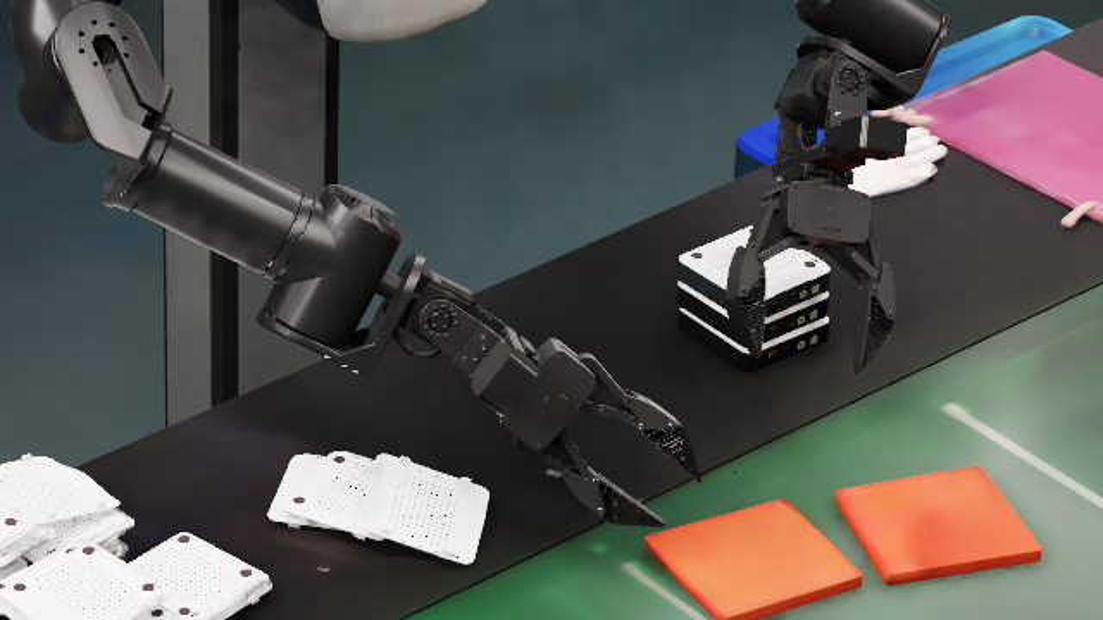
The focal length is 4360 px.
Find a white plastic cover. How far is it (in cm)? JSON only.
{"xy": [462, 524], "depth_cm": 367.1}
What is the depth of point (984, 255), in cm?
409.5
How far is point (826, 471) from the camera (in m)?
3.780
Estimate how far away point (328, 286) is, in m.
3.504
